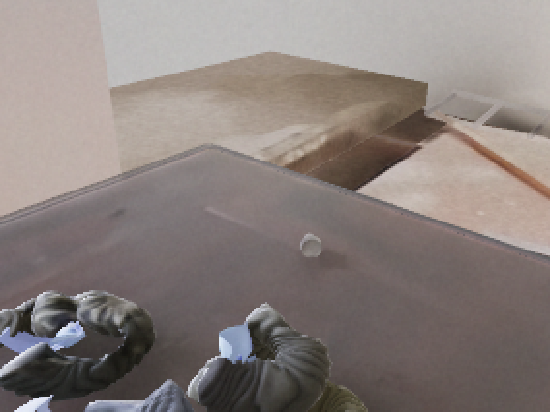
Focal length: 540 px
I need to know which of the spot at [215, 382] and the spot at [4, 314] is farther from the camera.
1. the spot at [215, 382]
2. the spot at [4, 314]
2. the spot at [4, 314]
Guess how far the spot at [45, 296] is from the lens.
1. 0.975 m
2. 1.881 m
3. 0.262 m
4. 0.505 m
3. 0.262 m
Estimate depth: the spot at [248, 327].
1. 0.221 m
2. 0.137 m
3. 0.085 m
1. 0.221 m
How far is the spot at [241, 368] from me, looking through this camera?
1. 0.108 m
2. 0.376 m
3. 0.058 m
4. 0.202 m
4. 0.202 m
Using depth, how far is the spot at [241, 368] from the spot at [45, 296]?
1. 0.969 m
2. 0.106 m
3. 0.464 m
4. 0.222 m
2. 0.106 m
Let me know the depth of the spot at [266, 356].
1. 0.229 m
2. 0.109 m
1. 0.229 m
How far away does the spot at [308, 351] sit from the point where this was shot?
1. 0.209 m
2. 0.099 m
1. 0.209 m
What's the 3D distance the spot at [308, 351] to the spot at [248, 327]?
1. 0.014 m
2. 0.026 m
2. 0.026 m
